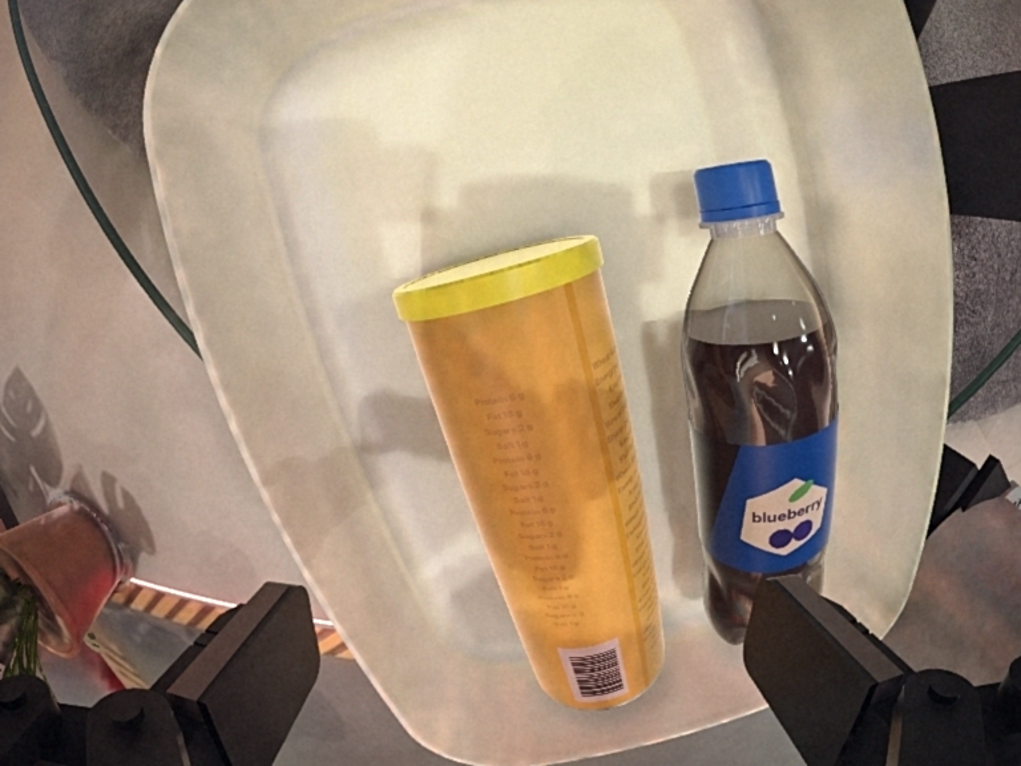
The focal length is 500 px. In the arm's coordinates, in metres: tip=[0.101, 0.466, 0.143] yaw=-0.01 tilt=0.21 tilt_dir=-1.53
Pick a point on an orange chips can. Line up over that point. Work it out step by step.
Orange chips can: at (524, 439)
Where the gripper would land: (523, 466)
Error right in the picture ≈ 0.000 m
Error up in the picture ≈ 0.009 m
Picture right, in the arm's axes = (cos(yaw), sin(yaw)) = (cos(-0.01), sin(-0.01)) = (1.000, -0.010)
Picture up, in the arm's axes = (-sin(yaw), cos(yaw)) = (0.010, 1.000)
Move = error right × picture right + error up × picture up = 0.000 × (1.000, -0.010) + 0.009 × (0.010, 1.000) = (0.000, 0.009) m
Target = tip + move = (0.101, 0.466) + (0.000, 0.009) = (0.101, 0.475) m
Length of the move = √(0.000² + 0.009²) = 0.009 m
Lined up to begin with (within 0.02 m)? 0.009 < 0.02, so yes
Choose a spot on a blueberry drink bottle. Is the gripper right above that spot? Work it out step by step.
Blueberry drink bottle: at (767, 480)
Where the gripper would land: (523, 466)
Error right in the picture ≈ 0.090 m
Error up in the picture ≈ -0.015 m
Picture right, in the arm's axes = (cos(yaw), sin(yaw)) = (cos(-0.01), sin(-0.01)) = (1.000, -0.010)
Picture up, in the arm's axes = (-sin(yaw), cos(yaw)) = (0.010, 1.000)
Move = error right × picture right + error up × picture up = 0.090 × (1.000, -0.010) + (-0.015) × (0.010, 1.000) = (0.090, -0.016) m
Target = tip + move = (0.101, 0.466) + (0.090, -0.016) = (0.191, 0.450) m
Length of the move = √(0.090² + (-0.016)²) = 0.091 m
Lined up (within 0.02 m)? 0.091 ≥ 0.02, so no
